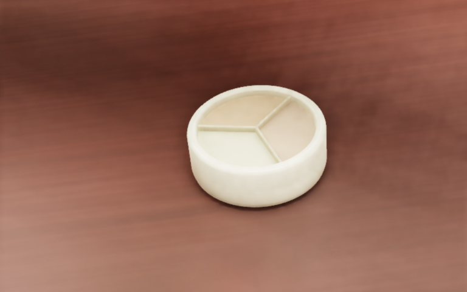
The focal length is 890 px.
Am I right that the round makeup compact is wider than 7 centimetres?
nope
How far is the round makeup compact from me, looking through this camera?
around 28.1 centimetres
